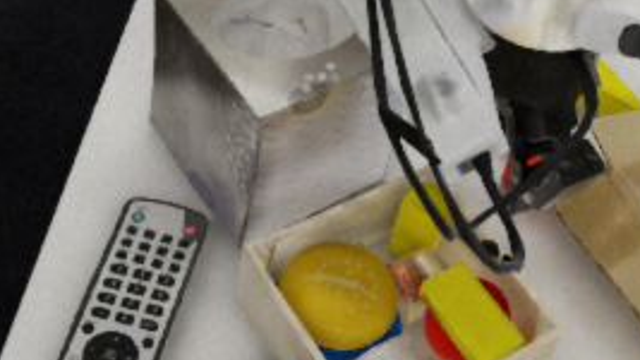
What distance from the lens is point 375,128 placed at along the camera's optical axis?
2.412 feet

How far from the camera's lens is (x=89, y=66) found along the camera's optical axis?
1.79 metres

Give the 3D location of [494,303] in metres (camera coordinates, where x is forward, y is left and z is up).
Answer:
(0.678, -0.098, -0.069)

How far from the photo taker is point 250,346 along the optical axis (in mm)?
717

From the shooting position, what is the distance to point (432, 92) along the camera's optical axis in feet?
1.93

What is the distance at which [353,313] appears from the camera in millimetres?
679

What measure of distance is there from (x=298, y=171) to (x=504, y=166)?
0.554 ft

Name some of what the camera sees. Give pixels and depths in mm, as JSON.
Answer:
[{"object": "remote", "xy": [101, 358], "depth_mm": 678}]

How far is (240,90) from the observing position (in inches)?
25.95

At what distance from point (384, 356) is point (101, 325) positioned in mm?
158

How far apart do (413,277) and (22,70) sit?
117.3 cm

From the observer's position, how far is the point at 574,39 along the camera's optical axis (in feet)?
1.94

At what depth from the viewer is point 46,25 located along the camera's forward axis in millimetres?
1824

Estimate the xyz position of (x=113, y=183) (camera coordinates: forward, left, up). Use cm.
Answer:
(77.2, 12.7, -0.2)
